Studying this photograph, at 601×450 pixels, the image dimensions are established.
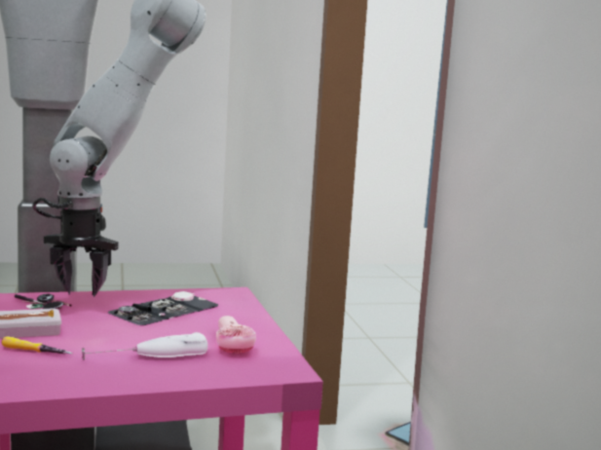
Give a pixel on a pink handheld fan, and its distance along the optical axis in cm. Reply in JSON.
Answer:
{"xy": [232, 330], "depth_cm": 137.8}

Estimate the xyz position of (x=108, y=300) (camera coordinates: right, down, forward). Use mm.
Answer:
(-392, 154, 1650)

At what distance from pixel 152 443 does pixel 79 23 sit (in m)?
0.968

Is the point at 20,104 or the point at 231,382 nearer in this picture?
the point at 231,382

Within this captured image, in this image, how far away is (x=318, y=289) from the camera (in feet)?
6.938

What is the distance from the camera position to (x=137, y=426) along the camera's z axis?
1.993 metres

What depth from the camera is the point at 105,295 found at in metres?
1.682

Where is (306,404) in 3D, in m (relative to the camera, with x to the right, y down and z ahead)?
(0.009, 0.288, 1.297)

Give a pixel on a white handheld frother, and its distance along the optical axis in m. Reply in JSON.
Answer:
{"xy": [169, 345], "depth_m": 1.344}

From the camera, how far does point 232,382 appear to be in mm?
1271

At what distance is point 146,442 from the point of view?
1.911 meters

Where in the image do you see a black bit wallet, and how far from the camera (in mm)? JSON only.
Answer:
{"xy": [200, 304], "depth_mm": 1650}

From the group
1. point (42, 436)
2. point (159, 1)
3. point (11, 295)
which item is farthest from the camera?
point (42, 436)

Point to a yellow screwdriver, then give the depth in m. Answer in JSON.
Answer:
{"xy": [30, 346], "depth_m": 1.341}

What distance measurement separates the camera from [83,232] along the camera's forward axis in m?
1.510

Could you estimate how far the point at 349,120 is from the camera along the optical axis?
204.0 centimetres

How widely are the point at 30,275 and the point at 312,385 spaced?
77.4 cm

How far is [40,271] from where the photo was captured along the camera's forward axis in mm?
1756

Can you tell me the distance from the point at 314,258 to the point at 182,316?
0.586 meters

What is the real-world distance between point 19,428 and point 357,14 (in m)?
1.281
